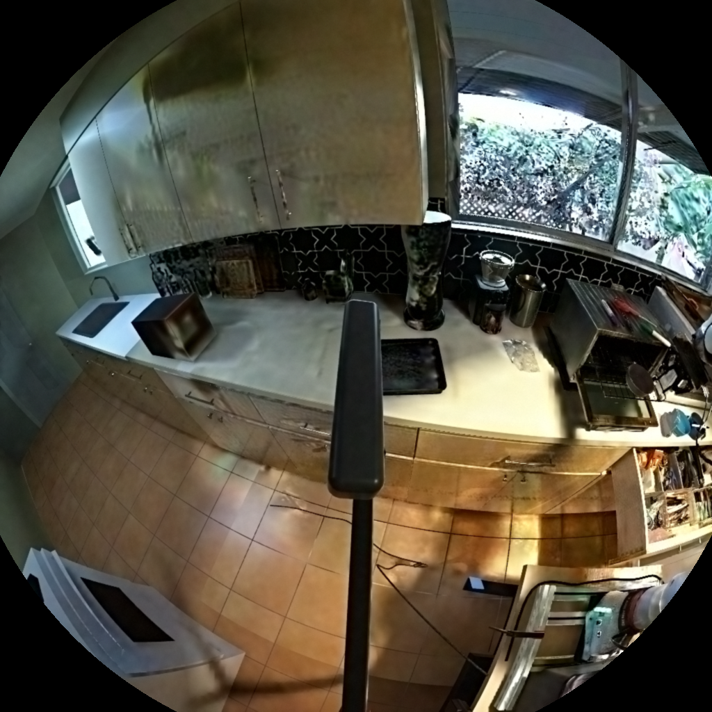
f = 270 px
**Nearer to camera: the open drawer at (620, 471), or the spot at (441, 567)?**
the open drawer at (620, 471)

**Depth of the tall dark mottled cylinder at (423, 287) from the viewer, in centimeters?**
approx. 90.4 centimeters

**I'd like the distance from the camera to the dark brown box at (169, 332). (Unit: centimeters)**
approx. 93.2 centimeters

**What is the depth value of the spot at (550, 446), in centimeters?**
approx. 66.3 centimeters

